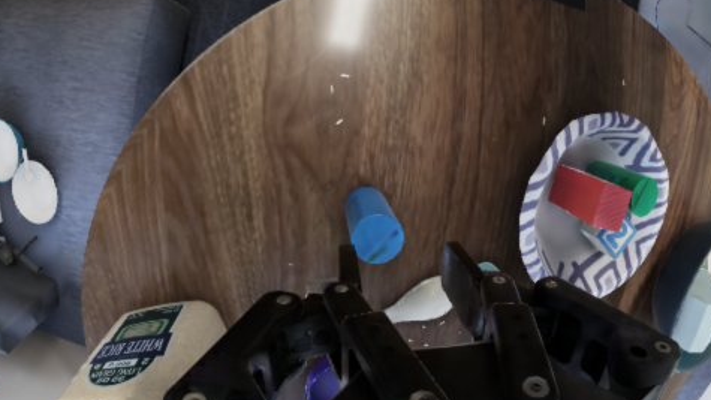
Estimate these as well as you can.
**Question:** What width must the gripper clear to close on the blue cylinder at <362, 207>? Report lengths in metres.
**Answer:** 0.027

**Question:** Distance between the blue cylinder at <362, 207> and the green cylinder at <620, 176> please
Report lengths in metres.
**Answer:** 0.188

